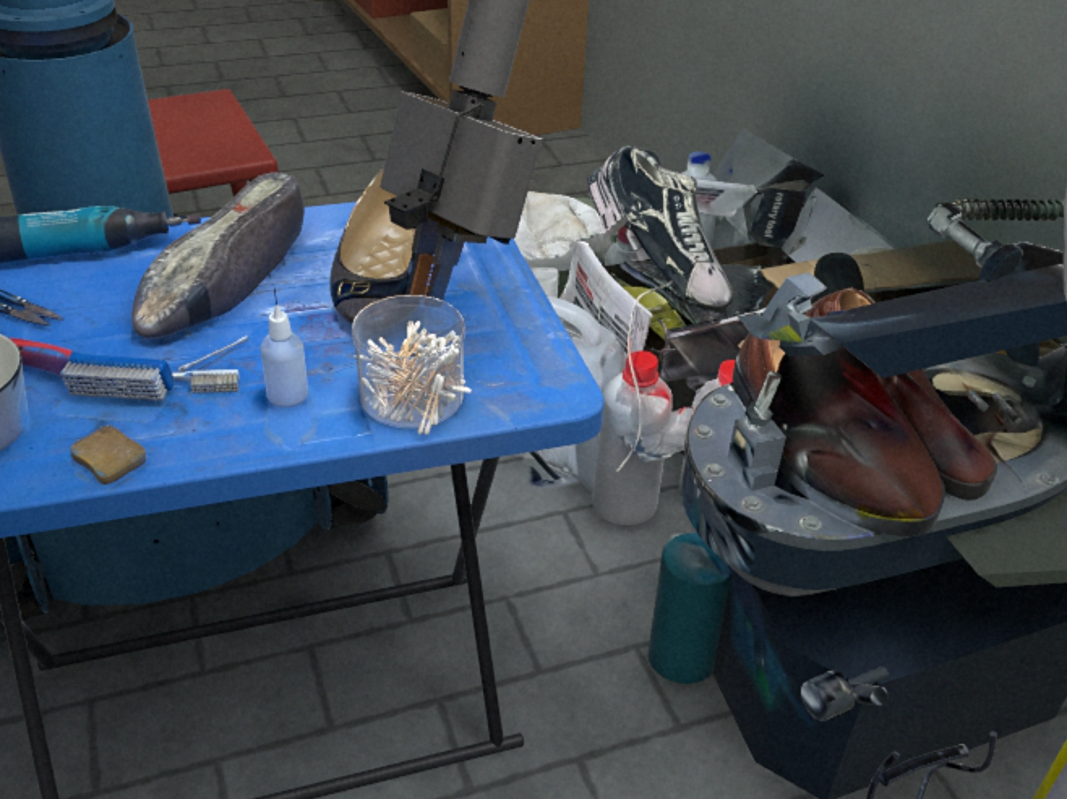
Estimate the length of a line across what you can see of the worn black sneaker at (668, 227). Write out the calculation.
Real size ≈ 10.8 cm
Opposite edges: (648, 255), (695, 193)
Apparent size = sqrt((695 - 648)^2 + (255 - 193)^2) = 78 px
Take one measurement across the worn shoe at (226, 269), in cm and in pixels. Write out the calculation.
Real size ≈ 8.2 cm
Opposite edges: (194, 228), (247, 296)
Apparent size = sqrt((247 - 194)^2 + (296 - 228)^2) = 86 px
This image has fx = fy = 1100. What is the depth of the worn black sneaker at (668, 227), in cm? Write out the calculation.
Distance from the camera = focal length * real size / apparent size = 1100 * 10.8 / 78 = 152.3 cm
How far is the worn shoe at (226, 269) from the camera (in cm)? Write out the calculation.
Distance from the camera = focal length * real size / apparent size = 1100 * 8.2 / 86 = 104.9 cm
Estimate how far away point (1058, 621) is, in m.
1.174
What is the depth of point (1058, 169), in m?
1.402
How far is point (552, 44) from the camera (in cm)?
239.3
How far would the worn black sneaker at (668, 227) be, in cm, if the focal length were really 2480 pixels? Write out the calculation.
Distance from the camera = focal length * real size / apparent size = 2480 * 10.8 / 78 = 343.4 cm
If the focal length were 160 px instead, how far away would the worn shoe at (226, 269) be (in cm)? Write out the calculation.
Distance from the camera = focal length * real size / apparent size = 160 * 8.2 / 86 = 15.3 cm
